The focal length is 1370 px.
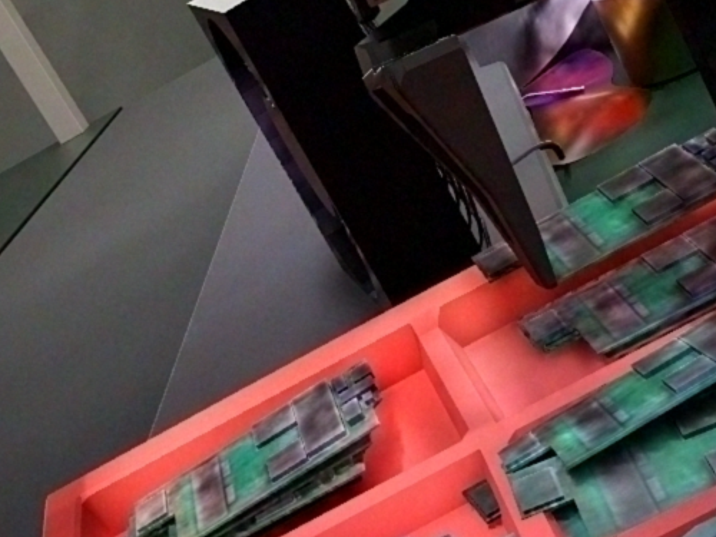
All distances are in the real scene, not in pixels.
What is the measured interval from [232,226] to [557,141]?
20.3cm

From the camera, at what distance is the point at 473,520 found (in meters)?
0.354

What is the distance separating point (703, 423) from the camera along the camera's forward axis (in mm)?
329

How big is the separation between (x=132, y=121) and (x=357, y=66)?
126.0cm

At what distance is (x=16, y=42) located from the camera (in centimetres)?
175.3

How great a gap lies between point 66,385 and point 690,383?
1.636ft

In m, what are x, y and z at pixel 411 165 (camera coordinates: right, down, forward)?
(0.018, -0.034, 0.457)

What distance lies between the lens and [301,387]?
42.9 cm

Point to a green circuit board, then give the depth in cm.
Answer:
[649, 202], 39.3 cm

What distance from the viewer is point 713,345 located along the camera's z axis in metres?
0.341

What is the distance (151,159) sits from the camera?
1328mm

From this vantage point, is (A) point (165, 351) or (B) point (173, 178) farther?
(B) point (173, 178)

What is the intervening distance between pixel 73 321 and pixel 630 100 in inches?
16.06

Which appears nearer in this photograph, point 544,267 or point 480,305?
point 544,267

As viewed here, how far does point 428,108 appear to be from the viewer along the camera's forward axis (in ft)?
1.135

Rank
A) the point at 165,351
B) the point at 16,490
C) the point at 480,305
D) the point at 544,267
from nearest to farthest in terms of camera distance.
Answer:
the point at 544,267, the point at 480,305, the point at 16,490, the point at 165,351

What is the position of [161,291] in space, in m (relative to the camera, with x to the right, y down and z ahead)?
(-0.121, 0.014, 0.843)

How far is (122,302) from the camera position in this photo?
86.9cm
